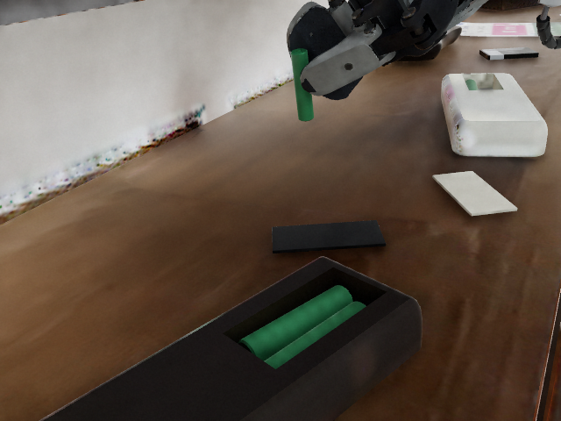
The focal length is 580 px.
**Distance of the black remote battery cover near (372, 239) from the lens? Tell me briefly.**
Close to 10.2 inches.

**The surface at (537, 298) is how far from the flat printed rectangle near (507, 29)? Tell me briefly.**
Estimated: 24.2 inches.

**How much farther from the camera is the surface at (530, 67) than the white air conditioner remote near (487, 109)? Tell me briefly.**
The surface at (530, 67) is 7.3 inches farther back.

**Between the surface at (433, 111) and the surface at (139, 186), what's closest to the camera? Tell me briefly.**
the surface at (139, 186)

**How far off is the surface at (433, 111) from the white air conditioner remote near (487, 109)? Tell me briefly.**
Estimated: 3.0 inches.

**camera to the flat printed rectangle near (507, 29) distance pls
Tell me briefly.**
Its depth is about 29.0 inches.

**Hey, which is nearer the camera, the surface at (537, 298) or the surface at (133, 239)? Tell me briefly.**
I'd say the surface at (537, 298).

